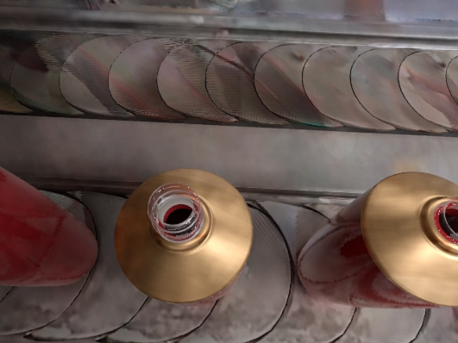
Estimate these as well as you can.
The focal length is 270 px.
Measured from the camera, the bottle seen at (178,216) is 21 cm away.
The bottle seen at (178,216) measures 8 cm across.
